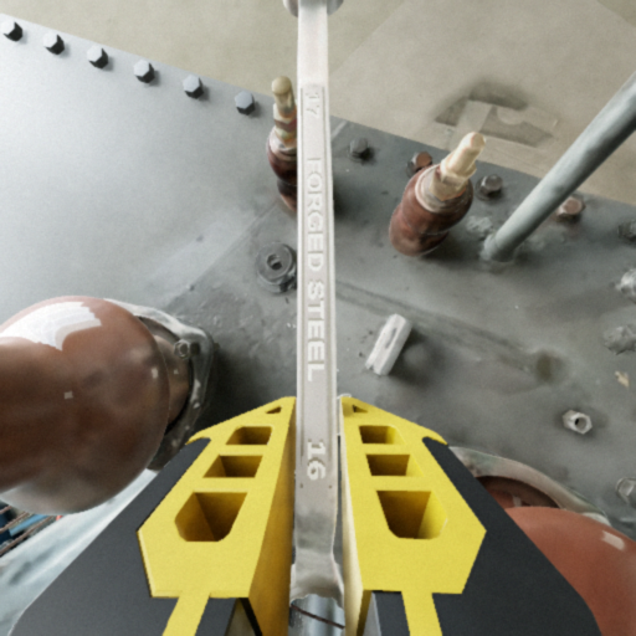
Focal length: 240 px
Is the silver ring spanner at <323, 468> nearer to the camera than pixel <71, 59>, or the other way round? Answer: the silver ring spanner at <323, 468>
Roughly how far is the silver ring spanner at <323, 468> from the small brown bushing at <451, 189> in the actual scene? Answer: 6.7 inches
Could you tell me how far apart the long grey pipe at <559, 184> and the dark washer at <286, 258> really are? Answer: 8.5 inches
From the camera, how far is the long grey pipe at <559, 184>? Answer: 6.6 inches
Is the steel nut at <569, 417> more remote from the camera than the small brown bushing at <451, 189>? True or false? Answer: true
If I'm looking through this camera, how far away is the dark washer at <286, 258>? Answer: 9.2 inches
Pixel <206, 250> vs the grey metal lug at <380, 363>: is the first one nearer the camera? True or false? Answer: false
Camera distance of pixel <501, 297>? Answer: 8.5 inches
